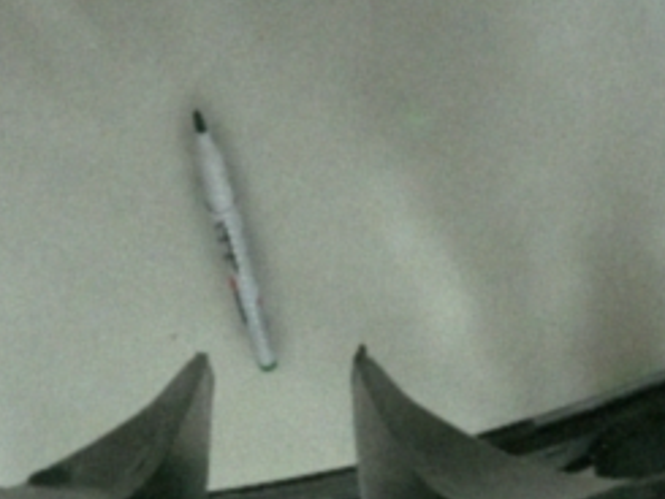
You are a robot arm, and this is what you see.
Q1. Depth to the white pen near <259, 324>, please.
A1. 22.0 centimetres.

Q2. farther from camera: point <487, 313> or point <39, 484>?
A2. Point <487, 313>.

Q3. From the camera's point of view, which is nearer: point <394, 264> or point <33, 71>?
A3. Point <33, 71>.

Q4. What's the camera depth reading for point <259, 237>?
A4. 19.9 centimetres.

